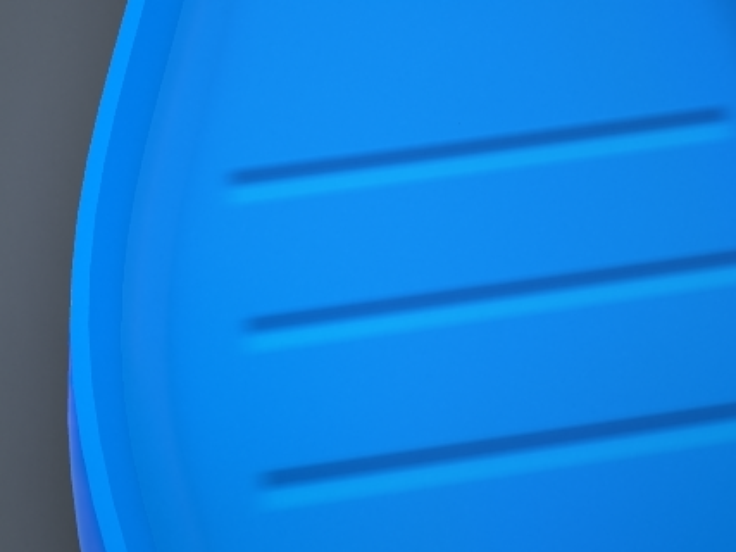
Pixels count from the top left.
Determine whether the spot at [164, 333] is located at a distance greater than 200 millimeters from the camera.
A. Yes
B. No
B

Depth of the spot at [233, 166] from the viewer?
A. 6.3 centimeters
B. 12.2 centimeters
B

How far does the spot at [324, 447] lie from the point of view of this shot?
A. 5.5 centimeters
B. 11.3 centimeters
B

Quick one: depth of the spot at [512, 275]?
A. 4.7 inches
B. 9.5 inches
A

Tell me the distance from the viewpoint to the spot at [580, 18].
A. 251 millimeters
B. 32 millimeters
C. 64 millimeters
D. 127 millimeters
D

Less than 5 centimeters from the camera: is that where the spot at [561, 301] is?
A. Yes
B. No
B

